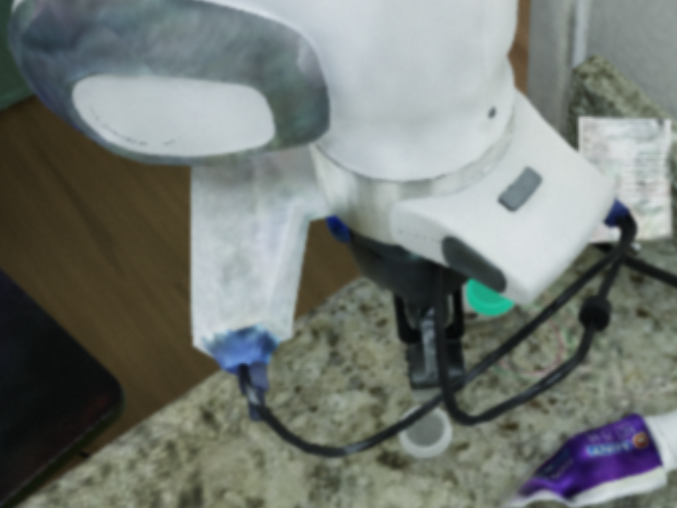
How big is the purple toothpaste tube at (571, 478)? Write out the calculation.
Actual size ≈ 9.5 cm
Edge pixels: (506, 503), (666, 443)
Size in the image = √((666 − 506)² + (503 − 443)²) = 171 px
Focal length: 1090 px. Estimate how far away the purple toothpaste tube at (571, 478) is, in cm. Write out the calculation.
Distance from the camera = focal length × actual size / size in the image = 1090 × 9.5 / 171 = 60.6 cm
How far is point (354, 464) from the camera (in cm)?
63.3
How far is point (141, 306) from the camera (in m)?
1.677
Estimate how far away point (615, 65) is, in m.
0.681
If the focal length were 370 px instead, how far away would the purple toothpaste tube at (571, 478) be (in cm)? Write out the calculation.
Distance from the camera = focal length × actual size / size in the image = 370 × 9.5 / 171 = 20.6 cm
